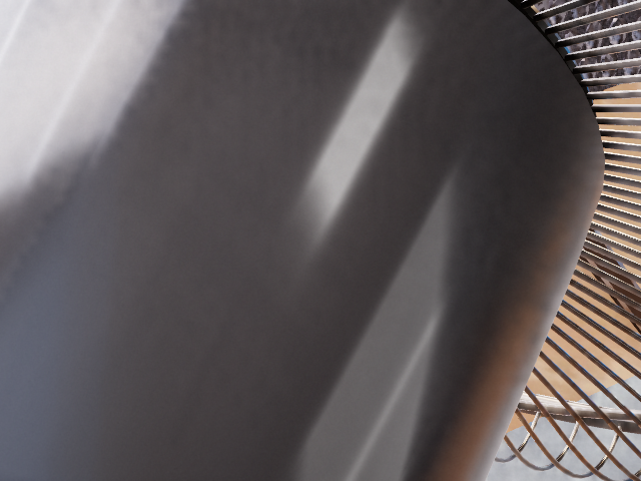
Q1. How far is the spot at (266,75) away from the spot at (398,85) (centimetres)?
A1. 2.0 cm.

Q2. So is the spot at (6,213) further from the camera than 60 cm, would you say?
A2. No.

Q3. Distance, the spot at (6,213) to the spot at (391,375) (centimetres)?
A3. 6.0 cm.

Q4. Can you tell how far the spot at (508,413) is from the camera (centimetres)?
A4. 29.5 cm.

